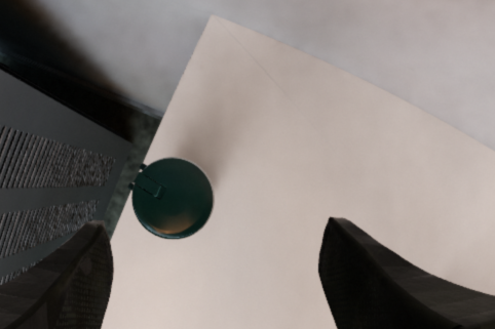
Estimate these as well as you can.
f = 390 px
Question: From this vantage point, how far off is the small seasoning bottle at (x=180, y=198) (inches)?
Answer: 6.4 inches or so.

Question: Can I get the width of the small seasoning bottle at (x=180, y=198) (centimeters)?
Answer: About 3.6 centimeters across.

